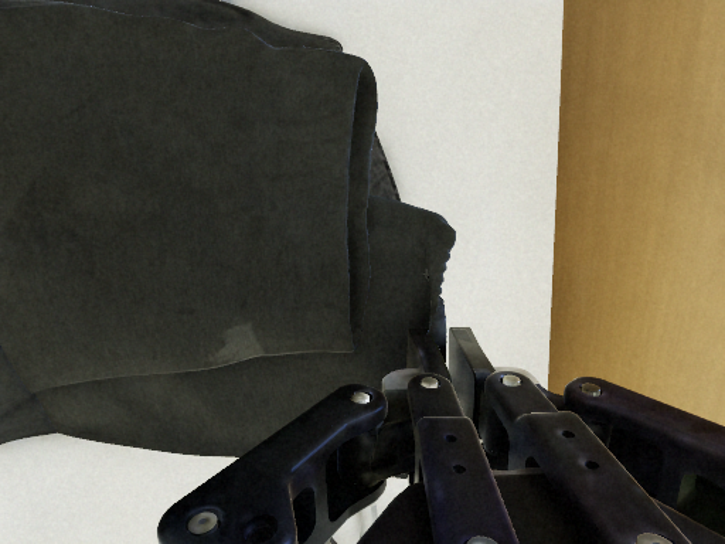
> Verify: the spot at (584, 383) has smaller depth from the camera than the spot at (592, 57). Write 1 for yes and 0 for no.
1
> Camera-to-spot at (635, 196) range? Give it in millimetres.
419 millimetres.
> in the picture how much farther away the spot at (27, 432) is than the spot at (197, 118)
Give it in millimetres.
118 millimetres.
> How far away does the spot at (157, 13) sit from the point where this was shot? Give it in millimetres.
246 millimetres.
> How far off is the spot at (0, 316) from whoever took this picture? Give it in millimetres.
250 millimetres.
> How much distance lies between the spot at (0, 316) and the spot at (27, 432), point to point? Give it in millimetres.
82 millimetres.
